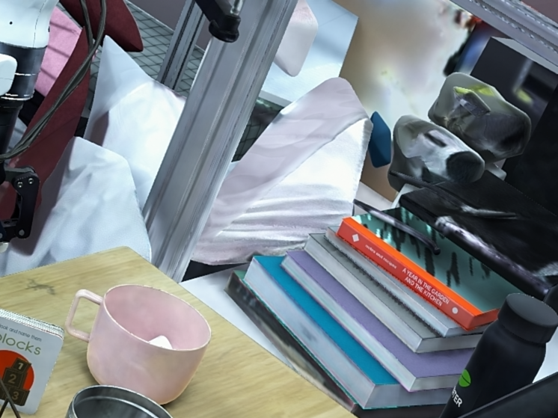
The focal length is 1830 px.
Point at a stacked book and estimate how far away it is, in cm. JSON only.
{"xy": [441, 372], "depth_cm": 223.6}
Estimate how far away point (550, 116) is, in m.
2.851
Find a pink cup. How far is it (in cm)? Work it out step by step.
Position in the image: (149, 309)
Opposite edges: (67, 316), (201, 361)
Apparent span = sqrt((201 - 67)^2 + (361 - 316)^2) = 141 px
Real span: about 15.7 cm
Depth = focal length * real span / apparent span = 1830 * 15.7 / 141 = 203.8 cm
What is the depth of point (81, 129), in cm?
258.8
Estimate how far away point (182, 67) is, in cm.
265.9
